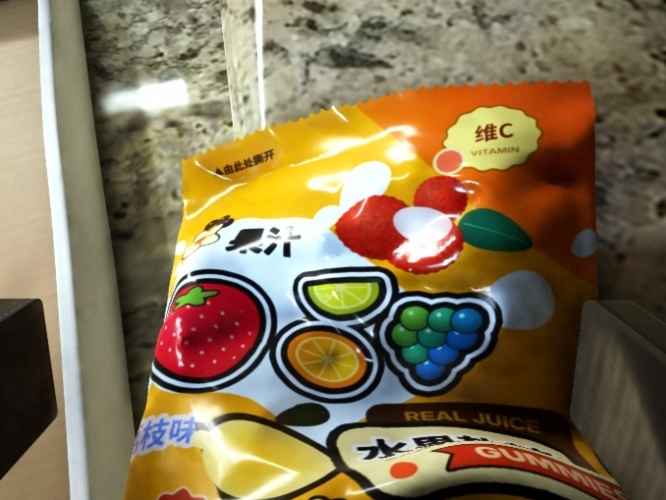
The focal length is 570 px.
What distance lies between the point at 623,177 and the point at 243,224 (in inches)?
3.34

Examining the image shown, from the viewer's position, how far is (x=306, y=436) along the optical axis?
0.087 meters

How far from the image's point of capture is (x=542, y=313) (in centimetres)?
10.3

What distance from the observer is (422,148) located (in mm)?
111

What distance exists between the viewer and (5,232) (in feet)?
0.865

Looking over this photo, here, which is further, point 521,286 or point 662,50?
point 662,50

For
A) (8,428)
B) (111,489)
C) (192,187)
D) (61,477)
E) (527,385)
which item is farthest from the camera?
(61,477)

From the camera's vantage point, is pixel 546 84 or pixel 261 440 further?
pixel 546 84

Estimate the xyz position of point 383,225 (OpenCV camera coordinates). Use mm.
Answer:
(10, -5, 108)

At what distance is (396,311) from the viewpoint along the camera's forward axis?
4.04 inches

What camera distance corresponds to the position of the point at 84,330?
0.205m

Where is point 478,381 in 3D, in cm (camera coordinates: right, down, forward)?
(2.6, 2.3, 10.0)

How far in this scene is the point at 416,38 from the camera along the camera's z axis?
0.148m

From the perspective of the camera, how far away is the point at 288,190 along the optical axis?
0.123 meters

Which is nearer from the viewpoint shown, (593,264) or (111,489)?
(593,264)

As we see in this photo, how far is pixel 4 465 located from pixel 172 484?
0.023 meters

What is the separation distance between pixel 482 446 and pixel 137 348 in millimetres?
191

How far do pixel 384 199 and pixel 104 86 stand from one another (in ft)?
0.798

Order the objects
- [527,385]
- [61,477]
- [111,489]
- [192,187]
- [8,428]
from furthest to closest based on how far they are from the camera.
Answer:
[61,477], [111,489], [192,187], [527,385], [8,428]

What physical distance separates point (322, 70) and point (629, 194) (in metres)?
0.078

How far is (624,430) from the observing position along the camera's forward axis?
0.255ft

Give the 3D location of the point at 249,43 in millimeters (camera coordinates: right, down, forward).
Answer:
(-22, -55, 153)

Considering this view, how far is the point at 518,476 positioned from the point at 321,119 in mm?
82
